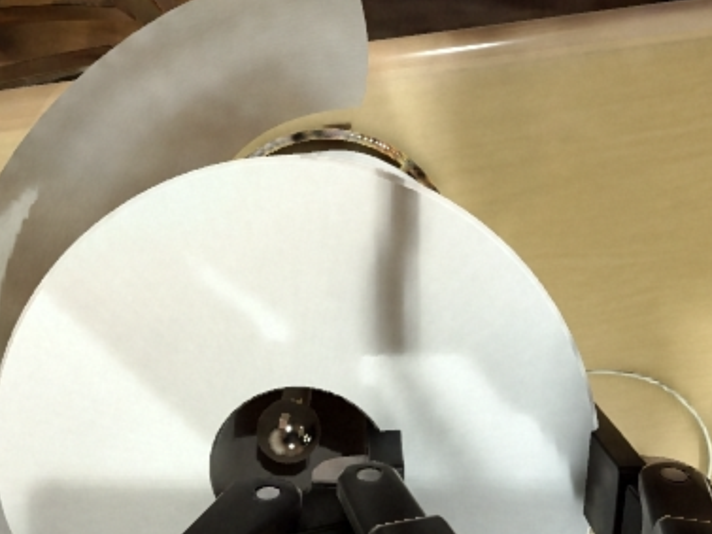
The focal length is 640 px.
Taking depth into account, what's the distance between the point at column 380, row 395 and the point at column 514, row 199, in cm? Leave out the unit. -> 30.8
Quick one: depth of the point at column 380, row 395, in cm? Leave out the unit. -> 14.1
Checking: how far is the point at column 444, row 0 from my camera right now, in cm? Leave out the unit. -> 113.4
